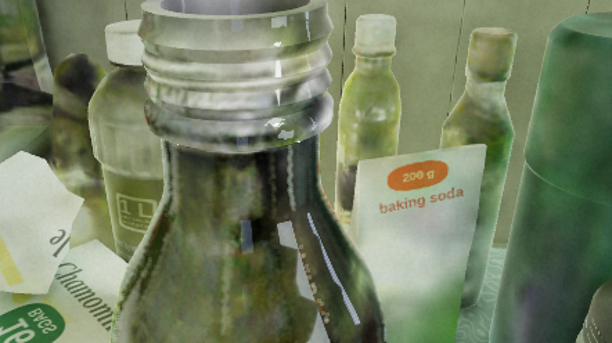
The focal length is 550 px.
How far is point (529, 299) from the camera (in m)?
0.273
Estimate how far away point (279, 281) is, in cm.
9.9
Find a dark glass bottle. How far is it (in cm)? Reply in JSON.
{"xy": [259, 322], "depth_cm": 9.8}
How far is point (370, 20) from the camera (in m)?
0.324
